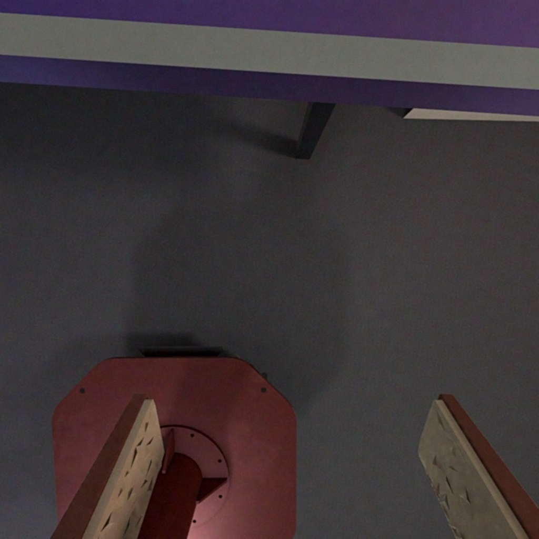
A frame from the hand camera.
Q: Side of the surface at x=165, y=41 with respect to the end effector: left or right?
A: Left
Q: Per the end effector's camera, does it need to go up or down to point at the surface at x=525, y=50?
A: Up
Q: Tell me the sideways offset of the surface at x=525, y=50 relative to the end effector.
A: Right: 0.12 meters
